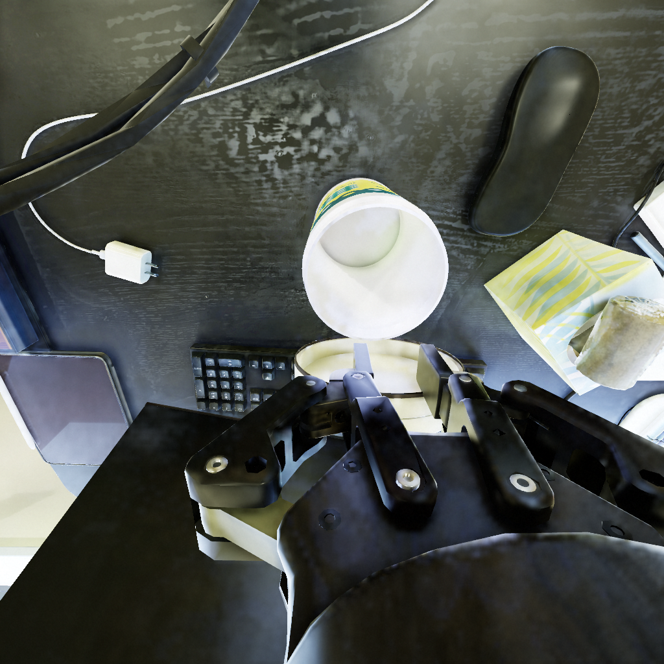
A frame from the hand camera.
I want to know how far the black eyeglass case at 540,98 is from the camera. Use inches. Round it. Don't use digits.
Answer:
Twelve inches
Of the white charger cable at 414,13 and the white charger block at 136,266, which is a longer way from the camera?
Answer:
The white charger block
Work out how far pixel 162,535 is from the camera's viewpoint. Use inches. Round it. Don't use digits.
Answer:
Twelve inches
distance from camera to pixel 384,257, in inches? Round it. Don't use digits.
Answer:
Sixteen inches
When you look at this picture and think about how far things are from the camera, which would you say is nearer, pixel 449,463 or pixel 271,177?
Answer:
Pixel 449,463
